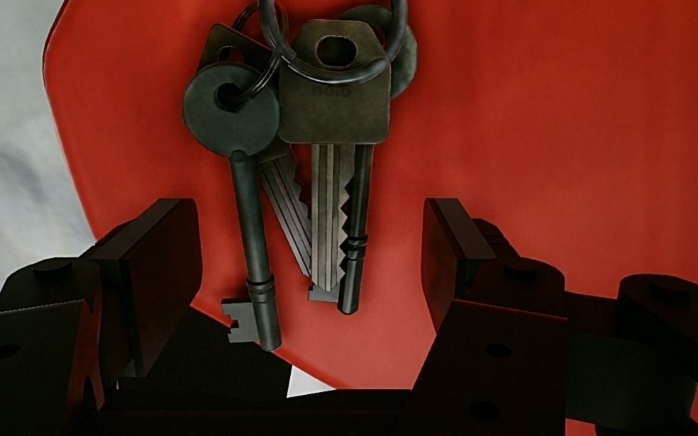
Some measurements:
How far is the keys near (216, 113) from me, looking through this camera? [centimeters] ~11.5 centimeters
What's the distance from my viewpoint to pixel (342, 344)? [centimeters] ~14.9 centimeters
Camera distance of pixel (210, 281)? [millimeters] ~143 millimeters
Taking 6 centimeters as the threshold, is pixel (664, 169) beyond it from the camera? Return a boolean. true
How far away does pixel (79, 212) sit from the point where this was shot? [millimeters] ~610 millimeters
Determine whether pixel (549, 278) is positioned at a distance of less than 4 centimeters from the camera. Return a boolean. false
